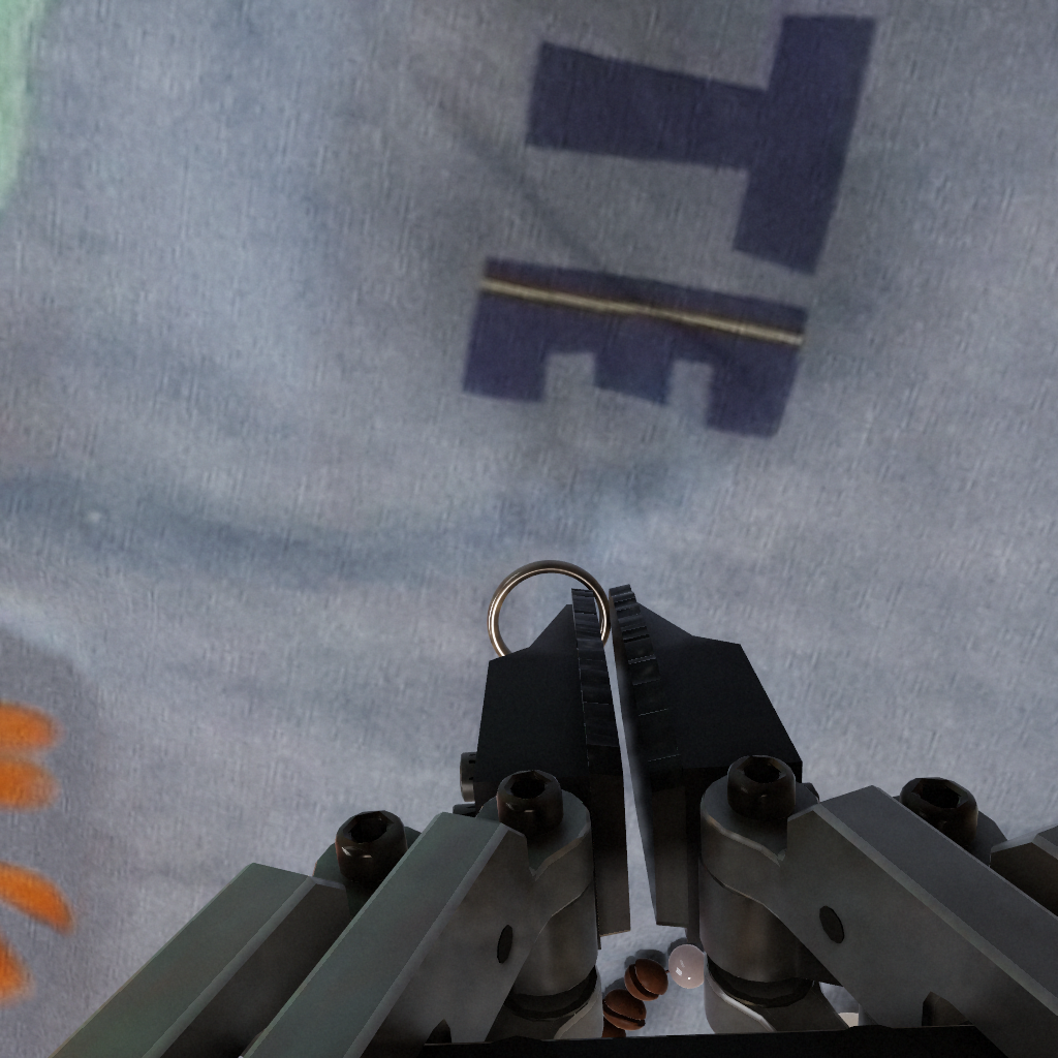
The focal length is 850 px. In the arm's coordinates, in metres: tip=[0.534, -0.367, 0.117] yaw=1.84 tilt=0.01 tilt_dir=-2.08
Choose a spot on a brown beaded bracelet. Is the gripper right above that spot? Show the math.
Brown beaded bracelet: pixel (629, 1006)
Spot straight below the gripper: (590, 559)
Error right in the picture: about 0.002 m
Error up in the picture: about -0.105 m
Picture right, in the arm's axes = (cos(yaw), sin(yaw)) = (cos(1.84), sin(1.84)) = (-0.266, 0.964)
Picture up, in the arm's axes = (-sin(yaw), cos(yaw)) = (-0.964, -0.266)
Move = error right * picture right + error up * picture up = 0.002 * (-0.266, 0.964) + (-0.105) * (-0.964, -0.266) = (0.101, 0.030) m
Goal = tip + move = (0.534, -0.367) + (0.101, 0.030) = (0.635, -0.337) m
Length of the move = sqrt(0.101^2 + 0.030^2) = 0.105 m
Lined up (within 0.02 m)? 0.105 >= 0.02, so no
